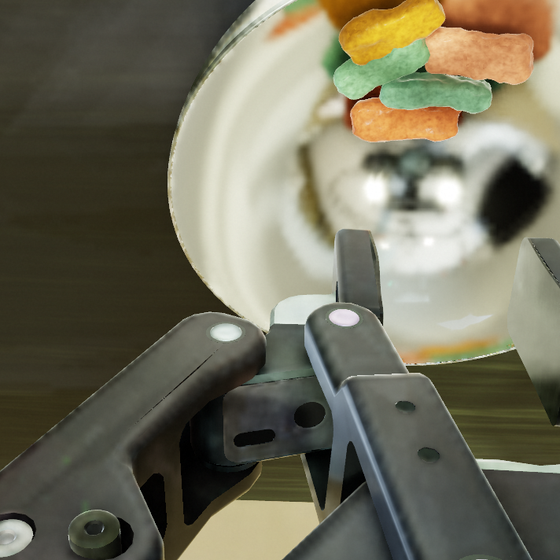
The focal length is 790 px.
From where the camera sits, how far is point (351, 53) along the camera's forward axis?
8.45 inches

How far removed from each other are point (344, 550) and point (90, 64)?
0.184 m

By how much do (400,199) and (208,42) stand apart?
75 millimetres

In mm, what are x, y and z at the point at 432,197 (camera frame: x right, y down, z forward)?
(47, -26, 247)

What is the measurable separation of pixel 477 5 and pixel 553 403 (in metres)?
0.115

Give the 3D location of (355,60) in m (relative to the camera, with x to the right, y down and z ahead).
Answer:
(0.020, -0.059, 0.218)

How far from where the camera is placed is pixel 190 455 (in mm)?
129

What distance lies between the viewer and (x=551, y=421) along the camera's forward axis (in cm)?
14.3

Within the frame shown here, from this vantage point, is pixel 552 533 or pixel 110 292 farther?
pixel 110 292

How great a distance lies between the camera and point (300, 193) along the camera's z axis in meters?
0.241

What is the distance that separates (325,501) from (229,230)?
0.382 ft

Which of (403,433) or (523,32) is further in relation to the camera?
(523,32)

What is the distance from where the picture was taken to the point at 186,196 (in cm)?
20.3

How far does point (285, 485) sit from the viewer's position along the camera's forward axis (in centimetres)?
40.8

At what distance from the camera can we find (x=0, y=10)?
0.220 meters

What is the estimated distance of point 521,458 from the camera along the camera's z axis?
1.253ft

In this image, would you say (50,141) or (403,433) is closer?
(403,433)
